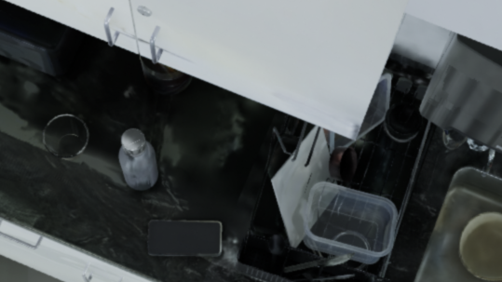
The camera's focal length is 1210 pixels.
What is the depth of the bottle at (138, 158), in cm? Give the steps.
Real size ≈ 6.9 cm
Edge pixels: (120, 162), (155, 156)
Size in the image = √((155 - 120)² + (162 - 156)²) = 36 px
Depth = focal length × real size / size in the image = 1210 × 6.9 / 36 = 231.9 cm
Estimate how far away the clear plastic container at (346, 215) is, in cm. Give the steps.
Real size ≈ 17.6 cm
Edge pixels: (305, 211), (393, 235)
Size in the image = √((393 - 305)² + (235 - 211)²) = 91 px
Depth = focal length × real size / size in the image = 1210 × 17.6 / 91 = 234.0 cm
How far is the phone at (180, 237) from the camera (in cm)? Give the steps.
Real size ≈ 15.0 cm
Edge pixels: (148, 237), (221, 237)
Size in the image = 221 - 148 = 73 px
Depth = focal length × real size / size in the image = 1210 × 15.0 / 73 = 248.6 cm
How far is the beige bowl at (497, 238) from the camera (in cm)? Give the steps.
Real size ≈ 15.1 cm
Edge pixels: (493, 211), (493, 281)
Size in the image = 281 - 211 = 70 px
Depth = focal length × real size / size in the image = 1210 × 15.1 / 70 = 261.0 cm
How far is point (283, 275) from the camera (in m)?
2.401
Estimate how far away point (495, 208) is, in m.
2.677
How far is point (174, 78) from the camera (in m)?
2.463
